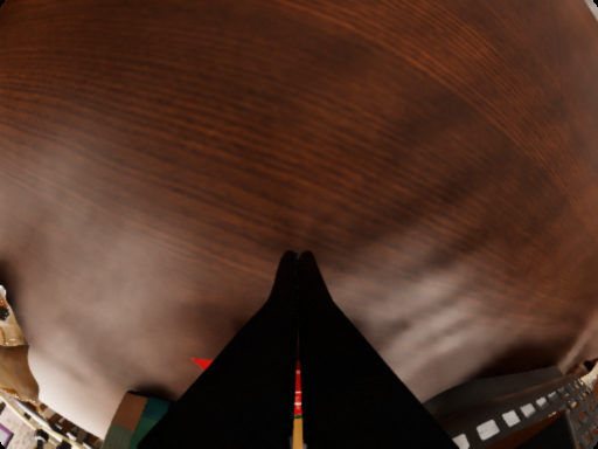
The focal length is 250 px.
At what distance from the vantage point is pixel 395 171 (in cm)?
8.8

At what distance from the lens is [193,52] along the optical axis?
0.069 m

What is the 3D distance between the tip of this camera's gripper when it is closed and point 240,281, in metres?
0.030

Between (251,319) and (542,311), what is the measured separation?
0.760 feet

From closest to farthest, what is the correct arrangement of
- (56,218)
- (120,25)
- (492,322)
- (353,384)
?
(353,384) → (120,25) → (56,218) → (492,322)

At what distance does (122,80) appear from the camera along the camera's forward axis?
0.070m

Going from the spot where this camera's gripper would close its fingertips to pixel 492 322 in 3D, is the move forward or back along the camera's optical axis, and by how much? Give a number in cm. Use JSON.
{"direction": "forward", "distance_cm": 3.3}

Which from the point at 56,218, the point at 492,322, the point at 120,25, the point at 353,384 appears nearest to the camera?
the point at 353,384

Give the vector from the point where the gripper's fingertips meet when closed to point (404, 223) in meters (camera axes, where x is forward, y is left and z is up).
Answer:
(0.003, -0.042, 0.015)

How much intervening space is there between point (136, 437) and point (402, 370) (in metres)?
0.194

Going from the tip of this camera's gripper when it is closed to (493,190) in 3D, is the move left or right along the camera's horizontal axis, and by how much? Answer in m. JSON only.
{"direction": "right", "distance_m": 0.088}

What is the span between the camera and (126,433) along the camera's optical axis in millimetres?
110

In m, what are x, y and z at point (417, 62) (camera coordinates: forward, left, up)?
(0.072, -0.043, 0.058)

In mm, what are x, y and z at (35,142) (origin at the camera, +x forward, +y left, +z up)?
(74, 133, 42)

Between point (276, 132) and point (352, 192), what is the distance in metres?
0.035

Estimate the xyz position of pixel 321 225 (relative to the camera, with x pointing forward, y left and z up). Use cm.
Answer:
(9.6, -0.9, 0.0)

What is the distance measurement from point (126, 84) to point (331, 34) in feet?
0.253

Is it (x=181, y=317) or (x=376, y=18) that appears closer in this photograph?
(x=376, y=18)

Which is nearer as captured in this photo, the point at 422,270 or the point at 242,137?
the point at 242,137

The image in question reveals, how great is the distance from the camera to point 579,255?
11.3 centimetres

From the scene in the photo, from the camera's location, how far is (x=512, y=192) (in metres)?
0.092

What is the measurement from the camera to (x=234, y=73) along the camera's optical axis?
0.241 ft

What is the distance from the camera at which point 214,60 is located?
7.1 cm

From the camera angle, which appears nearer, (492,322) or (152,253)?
(152,253)

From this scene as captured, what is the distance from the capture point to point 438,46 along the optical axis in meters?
0.069

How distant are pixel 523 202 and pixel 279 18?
13.8 centimetres

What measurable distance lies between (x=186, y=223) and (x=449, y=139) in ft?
0.357
